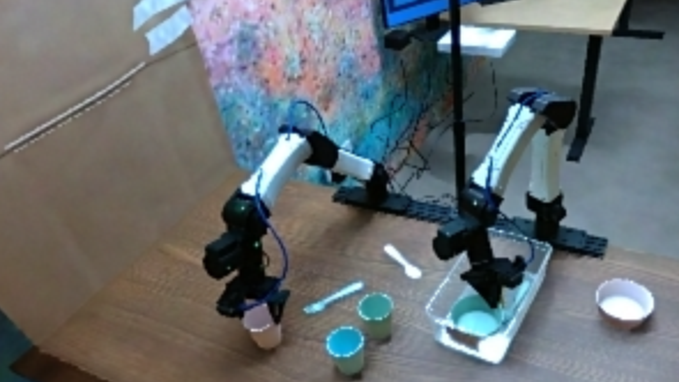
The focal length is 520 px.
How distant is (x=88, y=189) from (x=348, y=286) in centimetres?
69.6

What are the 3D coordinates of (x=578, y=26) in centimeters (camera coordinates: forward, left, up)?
(240.4, -112.2, 74.7)

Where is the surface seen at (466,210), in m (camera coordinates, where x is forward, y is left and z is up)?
(1.076, -0.272, -0.045)

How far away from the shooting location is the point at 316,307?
128.2 centimetres

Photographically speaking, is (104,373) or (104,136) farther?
(104,136)

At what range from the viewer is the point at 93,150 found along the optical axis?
1.421 metres

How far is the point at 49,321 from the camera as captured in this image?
1.388 m

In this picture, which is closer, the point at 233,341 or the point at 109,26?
the point at 233,341

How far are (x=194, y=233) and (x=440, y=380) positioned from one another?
2.948ft

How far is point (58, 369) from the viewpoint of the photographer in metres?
1.290

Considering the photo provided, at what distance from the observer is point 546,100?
1.007 m

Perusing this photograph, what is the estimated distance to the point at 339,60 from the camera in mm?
2327

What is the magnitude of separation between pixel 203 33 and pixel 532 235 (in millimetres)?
1125

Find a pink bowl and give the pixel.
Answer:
(629, 295)

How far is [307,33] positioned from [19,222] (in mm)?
1215

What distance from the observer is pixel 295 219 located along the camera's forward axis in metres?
1.591

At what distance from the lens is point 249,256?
1115 mm
